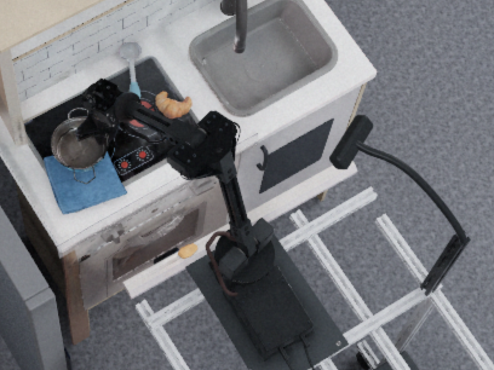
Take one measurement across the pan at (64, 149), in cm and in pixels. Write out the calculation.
Physical size ≈ 9.9 cm
Edge pixels: (61, 123), (99, 163)
Apparent size = √((99 - 61)² + (163 - 123)²) = 55 px
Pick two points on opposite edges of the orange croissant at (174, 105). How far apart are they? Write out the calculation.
Physical size ≈ 6.3 cm
Edge pixels: (155, 102), (190, 109)
Apparent size = √((190 - 155)² + (109 - 102)²) = 36 px
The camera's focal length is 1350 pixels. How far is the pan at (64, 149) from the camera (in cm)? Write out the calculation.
Depth = focal length × physical size / apparent size = 1350 × 9.9 / 55 = 243.0 cm
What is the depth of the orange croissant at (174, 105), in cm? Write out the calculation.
Depth = focal length × physical size / apparent size = 1350 × 6.3 / 36 = 236.2 cm
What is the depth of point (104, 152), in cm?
228.8
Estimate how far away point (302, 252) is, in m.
2.984
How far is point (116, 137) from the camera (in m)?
2.367
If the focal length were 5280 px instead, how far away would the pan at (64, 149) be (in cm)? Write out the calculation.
Depth = focal length × physical size / apparent size = 5280 × 9.9 / 55 = 950.4 cm
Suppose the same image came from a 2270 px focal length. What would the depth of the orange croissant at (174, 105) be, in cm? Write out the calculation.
Depth = focal length × physical size / apparent size = 2270 × 6.3 / 36 = 397.2 cm
